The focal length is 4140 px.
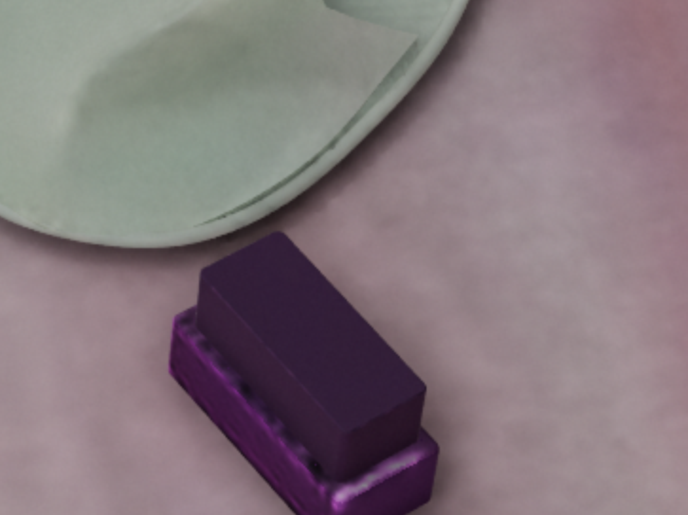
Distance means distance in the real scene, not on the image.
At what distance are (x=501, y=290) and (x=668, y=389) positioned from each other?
4.8 centimetres

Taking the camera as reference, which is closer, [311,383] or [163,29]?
[311,383]

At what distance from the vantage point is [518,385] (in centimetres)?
98.2

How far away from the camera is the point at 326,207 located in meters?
1.013

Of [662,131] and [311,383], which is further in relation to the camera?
[662,131]

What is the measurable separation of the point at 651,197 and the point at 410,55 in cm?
7.1

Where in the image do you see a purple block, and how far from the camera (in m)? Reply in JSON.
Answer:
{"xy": [275, 387], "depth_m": 0.937}

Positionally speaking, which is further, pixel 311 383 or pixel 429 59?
pixel 429 59

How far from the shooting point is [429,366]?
983 mm

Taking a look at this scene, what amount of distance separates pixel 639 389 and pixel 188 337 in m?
0.110

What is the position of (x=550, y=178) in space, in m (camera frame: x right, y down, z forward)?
(0.051, -0.019, 1.025)

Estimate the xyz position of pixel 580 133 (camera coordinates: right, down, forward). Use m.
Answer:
(0.059, -0.031, 1.035)

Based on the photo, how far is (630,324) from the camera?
3.269 feet

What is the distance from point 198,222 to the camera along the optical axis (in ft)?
3.269

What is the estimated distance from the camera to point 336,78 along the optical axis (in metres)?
1.026

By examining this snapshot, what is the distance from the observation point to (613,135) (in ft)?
3.398

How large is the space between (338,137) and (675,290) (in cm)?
9.2

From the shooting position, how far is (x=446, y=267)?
3.292ft
